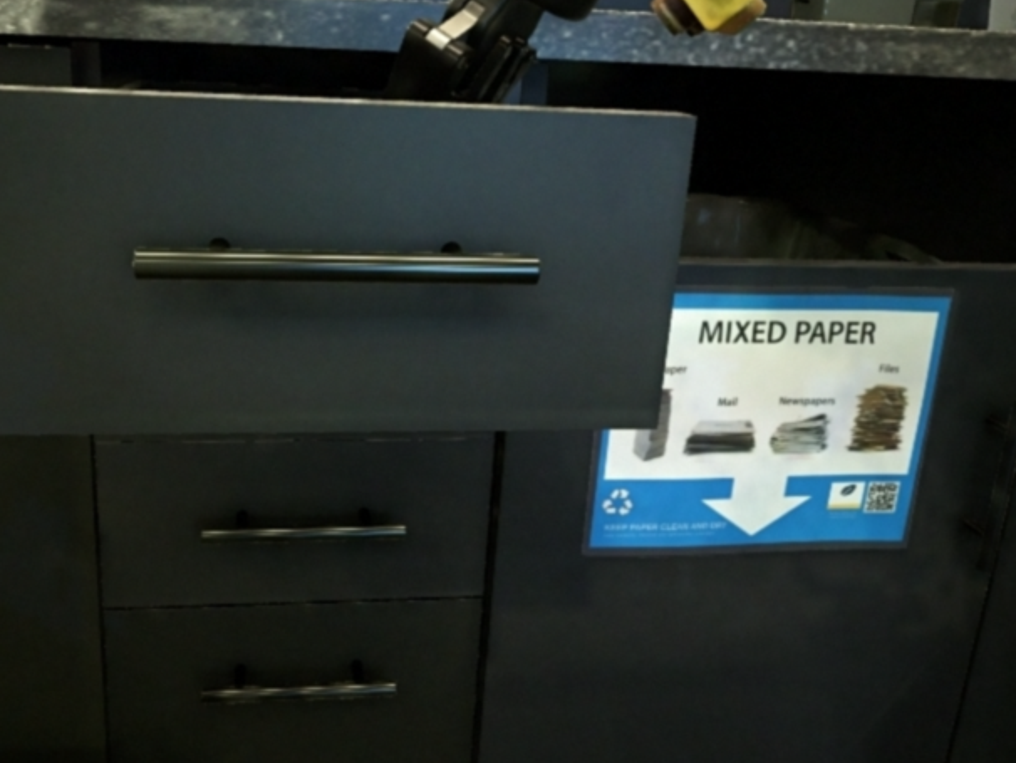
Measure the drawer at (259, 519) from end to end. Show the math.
Physical span ~ 30.4 cm
Endpoints: (99, 525), (489, 512)
Span in pixels = sqrt((489 - 99)**2 + (525 - 512)**2) = 390 px
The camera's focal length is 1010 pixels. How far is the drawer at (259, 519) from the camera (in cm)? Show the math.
Depth = focal length * physical span / span in pixels = 1010 * 30.4 / 390 = 78.7 cm
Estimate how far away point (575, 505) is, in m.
0.816
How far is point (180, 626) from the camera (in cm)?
80.3
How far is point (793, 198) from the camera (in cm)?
120.5
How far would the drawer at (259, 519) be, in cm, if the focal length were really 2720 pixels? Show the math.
Depth = focal length * physical span / span in pixels = 2720 * 30.4 / 390 = 212.0 cm
